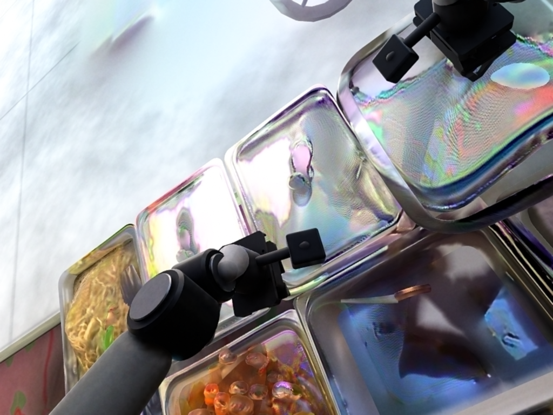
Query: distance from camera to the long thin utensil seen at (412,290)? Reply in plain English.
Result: The long thin utensil seen at (412,290) has a depth from the camera of 54cm.
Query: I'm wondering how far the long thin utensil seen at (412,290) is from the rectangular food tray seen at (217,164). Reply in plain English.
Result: The estimated distance from the long thin utensil seen at (412,290) to the rectangular food tray seen at (217,164) is 46cm.
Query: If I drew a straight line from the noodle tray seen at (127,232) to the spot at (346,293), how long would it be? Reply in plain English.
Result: The vector from the noodle tray seen at (127,232) to the spot at (346,293) has a length of 54cm.
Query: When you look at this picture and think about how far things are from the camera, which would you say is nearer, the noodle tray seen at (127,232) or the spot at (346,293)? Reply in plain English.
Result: Between the noodle tray seen at (127,232) and the spot at (346,293), the one more in the foreground is the spot at (346,293).
